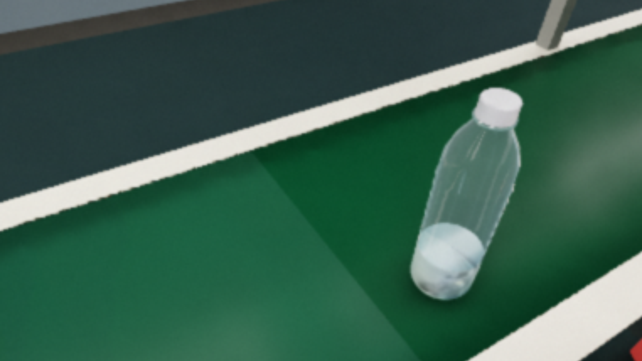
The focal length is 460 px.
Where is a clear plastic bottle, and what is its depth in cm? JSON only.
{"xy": [477, 186], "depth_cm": 35.5}
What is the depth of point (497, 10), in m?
0.998
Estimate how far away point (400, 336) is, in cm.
44.0
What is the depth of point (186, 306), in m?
0.458
